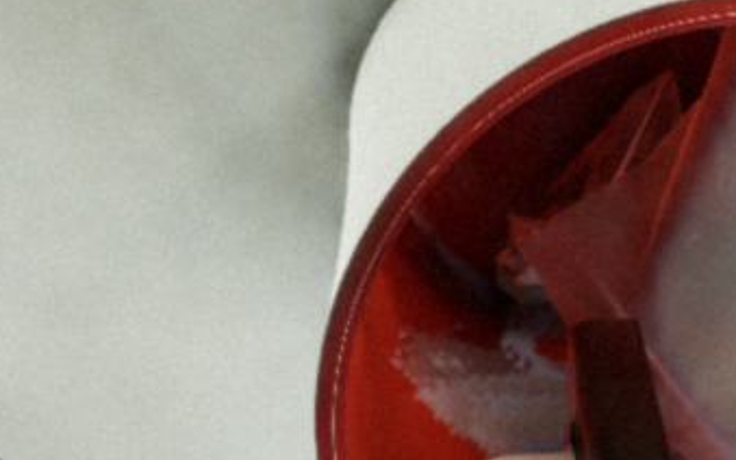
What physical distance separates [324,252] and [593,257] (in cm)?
7.6

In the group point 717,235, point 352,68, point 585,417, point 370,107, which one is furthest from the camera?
point 352,68

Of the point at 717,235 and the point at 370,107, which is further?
the point at 370,107

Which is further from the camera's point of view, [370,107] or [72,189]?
[72,189]

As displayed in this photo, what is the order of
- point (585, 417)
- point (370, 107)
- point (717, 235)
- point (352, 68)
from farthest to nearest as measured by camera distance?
point (352, 68) > point (370, 107) > point (717, 235) > point (585, 417)

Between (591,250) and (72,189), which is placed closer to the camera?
(591,250)

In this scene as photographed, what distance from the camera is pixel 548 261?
218mm

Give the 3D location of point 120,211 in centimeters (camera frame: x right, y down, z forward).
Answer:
(-4.3, -0.3, 27.0)

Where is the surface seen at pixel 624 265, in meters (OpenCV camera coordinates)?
(0.034, 0.005, 0.204)

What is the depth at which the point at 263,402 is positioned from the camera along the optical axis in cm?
28.4

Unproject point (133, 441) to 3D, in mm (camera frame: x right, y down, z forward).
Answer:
(-42, 38, 285)

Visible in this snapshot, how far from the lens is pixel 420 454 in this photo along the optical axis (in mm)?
203

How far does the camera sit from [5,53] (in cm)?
26.0

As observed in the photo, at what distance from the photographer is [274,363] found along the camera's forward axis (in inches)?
11.08

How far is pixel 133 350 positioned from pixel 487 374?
6.9cm

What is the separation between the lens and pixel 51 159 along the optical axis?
0.266 metres

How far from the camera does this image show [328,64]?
0.263 meters

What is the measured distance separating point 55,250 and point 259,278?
0.036 m

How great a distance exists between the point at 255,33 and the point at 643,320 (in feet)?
0.310

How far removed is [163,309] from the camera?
0.277 meters

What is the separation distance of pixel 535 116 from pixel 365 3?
0.034 m

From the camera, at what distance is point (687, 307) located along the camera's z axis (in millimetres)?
194

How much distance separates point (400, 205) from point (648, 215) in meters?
0.063
